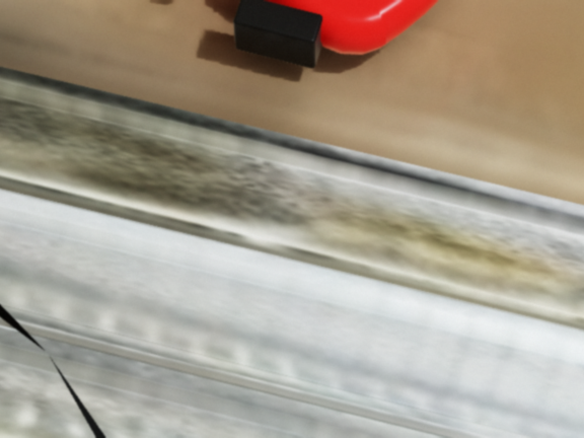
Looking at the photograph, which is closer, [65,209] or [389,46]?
[65,209]

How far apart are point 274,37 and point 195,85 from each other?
0.079ft

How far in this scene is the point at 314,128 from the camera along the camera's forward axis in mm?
475

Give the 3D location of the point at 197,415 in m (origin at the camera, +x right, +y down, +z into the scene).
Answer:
(-0.018, 0.037, 0.433)

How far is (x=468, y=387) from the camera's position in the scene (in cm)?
43.3

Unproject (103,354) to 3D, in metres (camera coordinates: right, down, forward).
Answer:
(-0.036, 0.026, 0.436)

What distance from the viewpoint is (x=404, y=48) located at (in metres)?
0.482

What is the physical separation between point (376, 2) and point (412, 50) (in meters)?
0.021

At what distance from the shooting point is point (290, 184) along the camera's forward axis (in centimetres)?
45.9

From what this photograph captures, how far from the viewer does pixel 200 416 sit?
43.3 cm

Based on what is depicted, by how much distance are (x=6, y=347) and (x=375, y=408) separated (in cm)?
7.2

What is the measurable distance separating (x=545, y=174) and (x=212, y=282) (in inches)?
2.98

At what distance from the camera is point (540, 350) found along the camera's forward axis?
1.440 feet

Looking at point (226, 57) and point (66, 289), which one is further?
point (226, 57)

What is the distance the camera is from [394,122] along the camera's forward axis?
1.559ft

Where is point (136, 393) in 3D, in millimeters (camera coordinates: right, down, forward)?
(-30, 34, 435)

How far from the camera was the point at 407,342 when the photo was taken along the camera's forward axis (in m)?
0.439

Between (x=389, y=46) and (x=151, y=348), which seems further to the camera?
(x=389, y=46)

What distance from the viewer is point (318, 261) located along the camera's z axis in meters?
0.453

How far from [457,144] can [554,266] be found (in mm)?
39

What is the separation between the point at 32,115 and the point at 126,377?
6.5 cm
